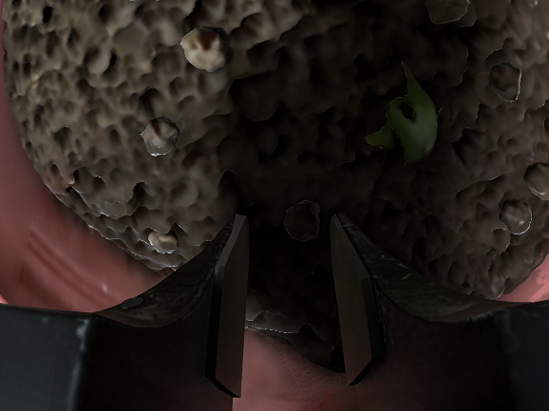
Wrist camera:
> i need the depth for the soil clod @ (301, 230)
~14.1 centimetres.
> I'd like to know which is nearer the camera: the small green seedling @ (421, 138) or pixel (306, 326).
The small green seedling @ (421, 138).
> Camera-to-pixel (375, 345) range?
~8.0 centimetres.
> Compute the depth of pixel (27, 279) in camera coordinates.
~13.7 centimetres.
